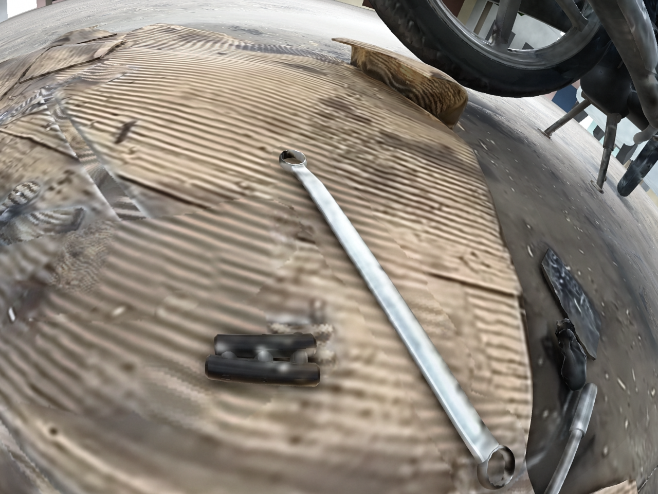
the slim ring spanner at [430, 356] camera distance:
0.11 meters.
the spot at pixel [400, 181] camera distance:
0.19 meters.
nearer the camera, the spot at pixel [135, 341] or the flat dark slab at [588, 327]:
The spot at pixel [135, 341].
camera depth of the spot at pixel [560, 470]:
0.07 meters.
